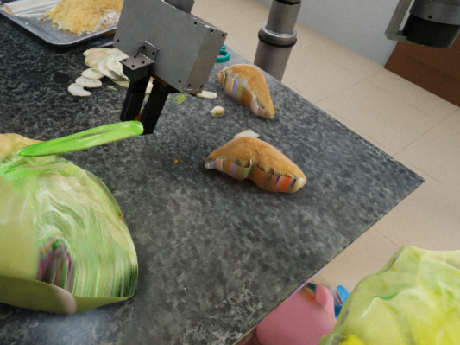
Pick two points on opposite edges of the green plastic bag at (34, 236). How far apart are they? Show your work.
Real size ≈ 18.0 cm
Opposite edges: (34, 140), (34, 309)
Size in pixels = 309 - 140 = 169 px
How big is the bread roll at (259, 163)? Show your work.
Real size ≈ 14.2 cm
Opposite edges: (218, 148), (306, 180)
Size in pixels = √((306 - 218)² + (180 - 148)²) = 94 px
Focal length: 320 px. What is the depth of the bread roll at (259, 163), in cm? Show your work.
Depth = focal length × real size / size in pixels = 320 × 14.2 / 94 = 48.3 cm
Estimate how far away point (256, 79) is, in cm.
61.3
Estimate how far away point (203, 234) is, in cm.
43.3
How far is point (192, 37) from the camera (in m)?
0.371
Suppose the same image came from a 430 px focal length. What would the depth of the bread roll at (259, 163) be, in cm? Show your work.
Depth = focal length × real size / size in pixels = 430 × 14.2 / 94 = 65.0 cm
